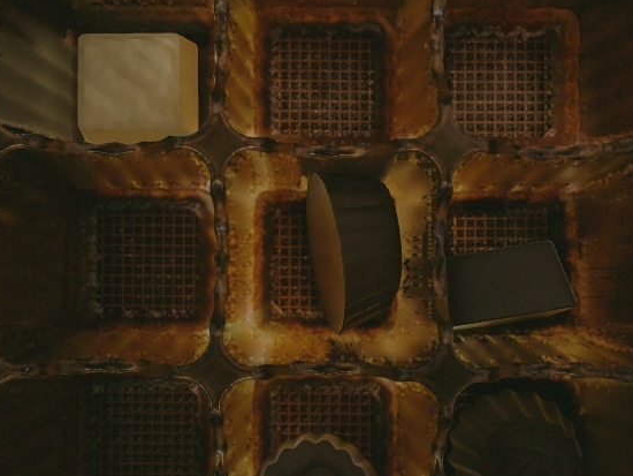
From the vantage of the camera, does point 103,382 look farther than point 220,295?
Yes

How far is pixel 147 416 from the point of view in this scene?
0.641ft

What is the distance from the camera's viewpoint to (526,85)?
0.656ft

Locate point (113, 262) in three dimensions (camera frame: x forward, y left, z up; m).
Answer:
(0.197, 0.050, -0.006)

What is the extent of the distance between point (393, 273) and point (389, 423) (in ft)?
0.133

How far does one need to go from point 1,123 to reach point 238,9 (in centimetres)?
5.4

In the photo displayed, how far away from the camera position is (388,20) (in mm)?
196

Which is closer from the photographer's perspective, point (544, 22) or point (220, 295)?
point (220, 295)

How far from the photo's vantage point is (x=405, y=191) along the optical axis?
18.0 centimetres

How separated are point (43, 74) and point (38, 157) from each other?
26 mm

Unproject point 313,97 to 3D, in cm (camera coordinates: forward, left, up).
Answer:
(19.9, 0.1, 3.4)

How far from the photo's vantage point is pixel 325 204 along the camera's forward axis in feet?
0.573

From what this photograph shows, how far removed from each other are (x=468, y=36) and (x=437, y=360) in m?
0.089

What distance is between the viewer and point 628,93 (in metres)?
0.170

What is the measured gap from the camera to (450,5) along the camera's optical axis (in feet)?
0.628

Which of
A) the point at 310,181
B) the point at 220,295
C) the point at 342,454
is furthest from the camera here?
the point at 310,181

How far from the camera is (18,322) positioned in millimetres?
162
